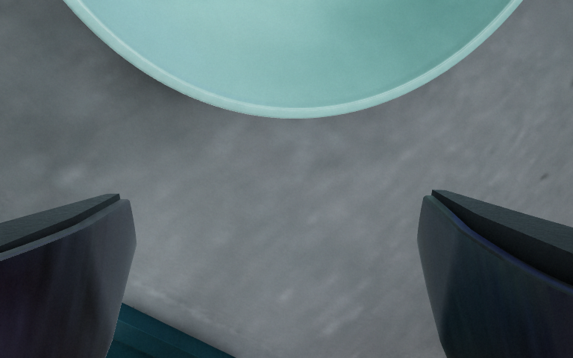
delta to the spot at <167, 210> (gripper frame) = left 4.3 cm; down 6.3 cm; forward 10.0 cm
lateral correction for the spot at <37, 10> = left
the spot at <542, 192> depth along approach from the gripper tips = 13.3 cm
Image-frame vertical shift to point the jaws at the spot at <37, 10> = up
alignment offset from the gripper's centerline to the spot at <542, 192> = right 11.5 cm; down 7.4 cm
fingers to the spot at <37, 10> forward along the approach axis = 9.3 cm
